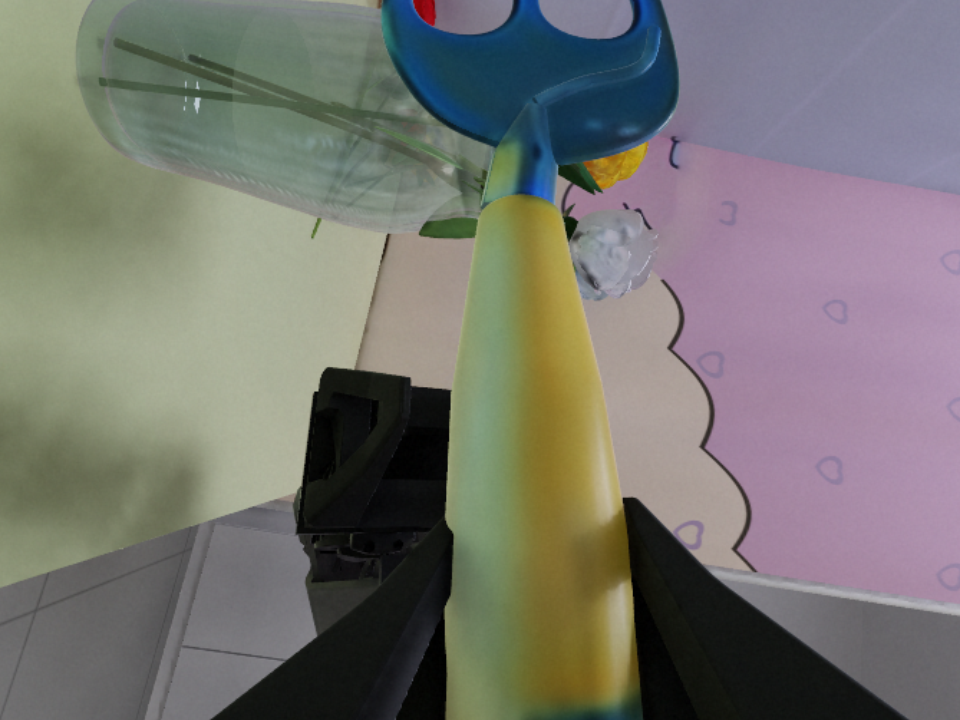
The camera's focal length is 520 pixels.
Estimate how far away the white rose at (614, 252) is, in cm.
23.9
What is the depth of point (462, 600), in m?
0.088
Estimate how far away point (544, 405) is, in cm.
9.6
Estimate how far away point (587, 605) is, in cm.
8.4
